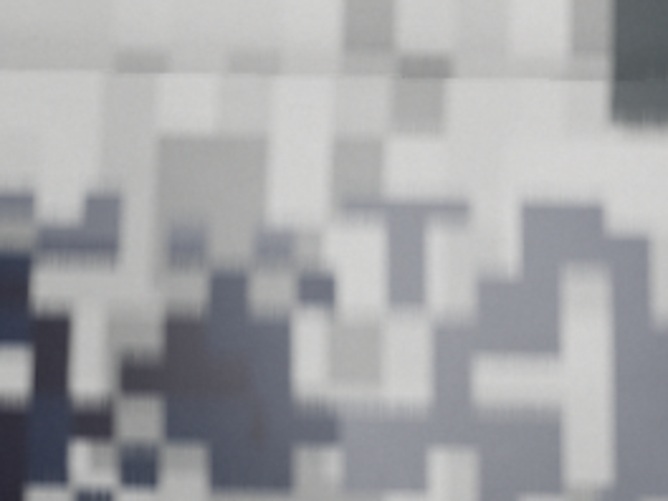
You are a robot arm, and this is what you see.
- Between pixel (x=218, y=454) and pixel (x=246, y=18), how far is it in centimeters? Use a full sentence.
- The straight-line distance between pixel (x=246, y=18) and pixel (x=218, y=454) is 2.8 cm.
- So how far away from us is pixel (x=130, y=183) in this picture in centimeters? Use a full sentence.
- The estimated depth of pixel (x=130, y=183) from the camera is 14.2 cm.
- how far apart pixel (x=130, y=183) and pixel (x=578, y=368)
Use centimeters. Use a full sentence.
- A straight line from pixel (x=130, y=183) to pixel (x=578, y=368) would be 3.0 cm long.
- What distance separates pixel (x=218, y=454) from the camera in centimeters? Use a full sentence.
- Seen from the camera, pixel (x=218, y=454) lies at a depth of 14.1 cm.
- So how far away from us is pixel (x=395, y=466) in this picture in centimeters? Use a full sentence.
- The depth of pixel (x=395, y=466) is 14.1 cm.
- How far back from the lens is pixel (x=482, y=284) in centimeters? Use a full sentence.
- Pixel (x=482, y=284) appears at a camera distance of 14.2 cm.
